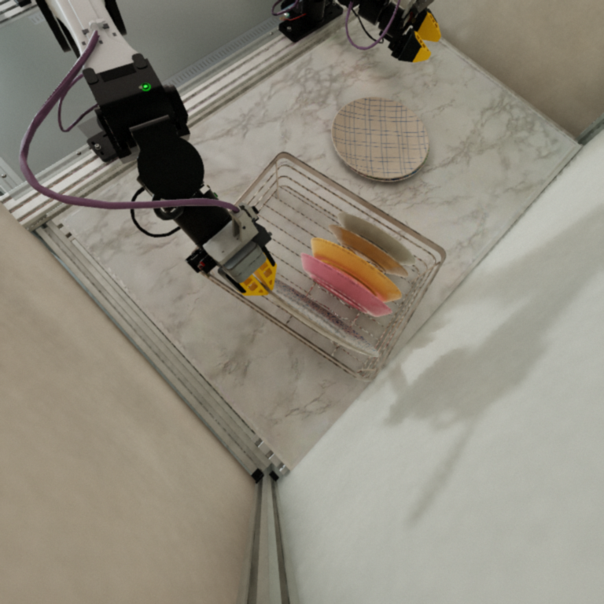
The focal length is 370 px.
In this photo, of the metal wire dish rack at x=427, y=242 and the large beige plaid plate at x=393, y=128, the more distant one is the large beige plaid plate.
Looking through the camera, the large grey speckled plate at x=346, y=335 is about 61.1 centimeters away.
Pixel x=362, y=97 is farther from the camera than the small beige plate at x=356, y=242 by 28.0 centimeters.
